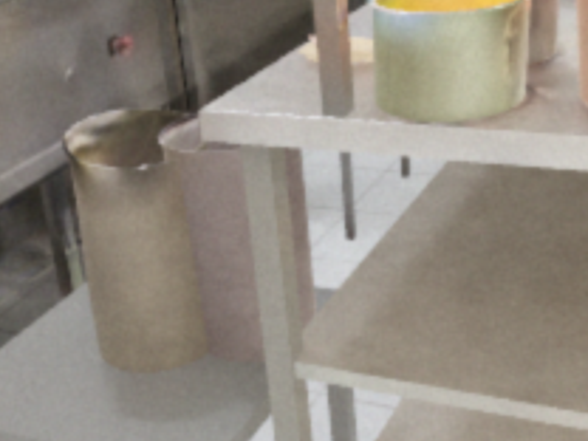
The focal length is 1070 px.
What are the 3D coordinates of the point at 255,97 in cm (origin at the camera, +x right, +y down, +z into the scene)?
(-4.3, -14.0, 121.6)

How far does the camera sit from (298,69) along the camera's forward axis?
4.284 feet

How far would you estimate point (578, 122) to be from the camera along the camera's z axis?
1046mm

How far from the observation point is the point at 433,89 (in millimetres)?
1067

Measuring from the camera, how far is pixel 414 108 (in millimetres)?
1085

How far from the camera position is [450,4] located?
119.2 centimetres

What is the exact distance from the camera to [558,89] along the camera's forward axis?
1147mm

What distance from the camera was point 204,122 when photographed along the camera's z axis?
47.12 inches

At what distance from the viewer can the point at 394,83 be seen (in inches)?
43.00

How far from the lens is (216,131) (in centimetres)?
119.5
